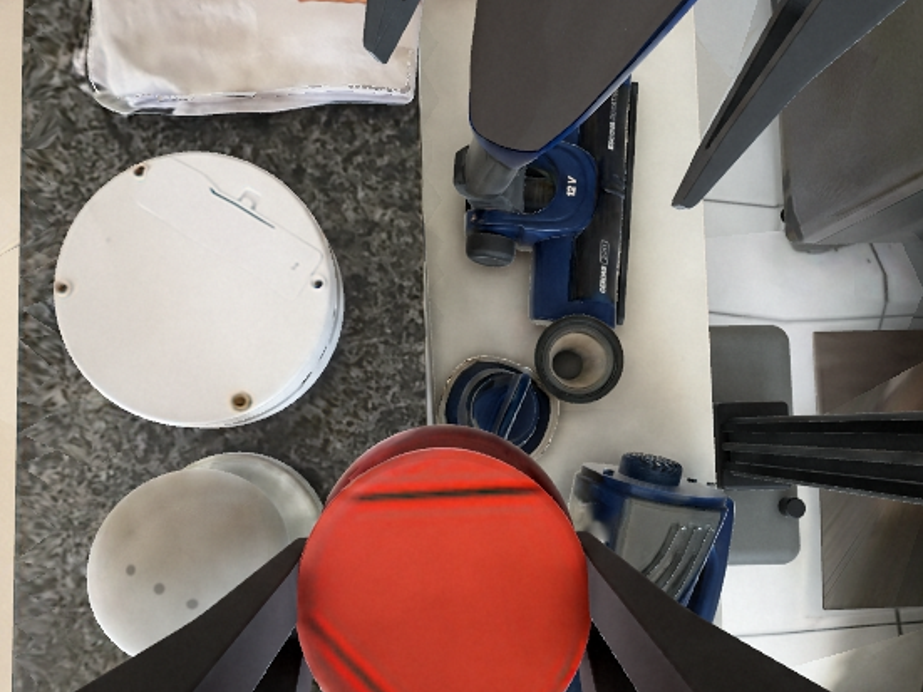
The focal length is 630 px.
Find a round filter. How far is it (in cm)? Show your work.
Location: (575, 352)
Opposite edges: (534, 359), (624, 359)
Size in pixels = 624 - 534 = 90 px
True size: about 7.1 cm
Distance = focal length * true size / size in pixels = 630 * 7.1 / 90 = 49.7 cm
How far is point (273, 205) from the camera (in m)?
0.354
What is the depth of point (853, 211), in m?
1.201
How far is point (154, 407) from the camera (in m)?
0.346
